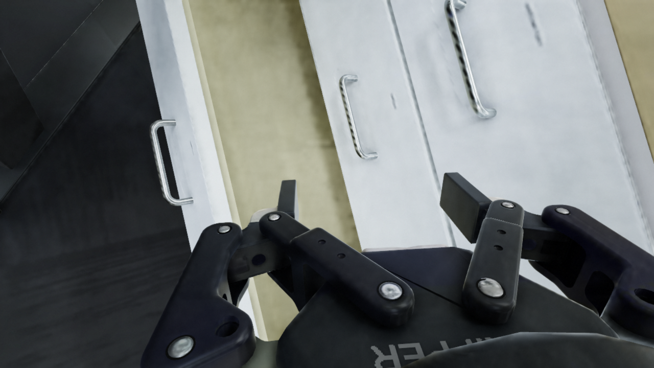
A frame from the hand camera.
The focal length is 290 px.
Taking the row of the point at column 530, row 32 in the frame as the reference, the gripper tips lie below it.
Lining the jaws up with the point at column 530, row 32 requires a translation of 5.5in right and 3.2in up.
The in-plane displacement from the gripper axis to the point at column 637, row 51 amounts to 6.8in right and 2.8in up.
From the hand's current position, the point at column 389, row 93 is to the right.
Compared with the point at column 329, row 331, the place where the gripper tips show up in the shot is higher.
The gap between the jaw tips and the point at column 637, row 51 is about 7.4in.
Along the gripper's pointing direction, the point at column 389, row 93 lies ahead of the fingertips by 7.4in.
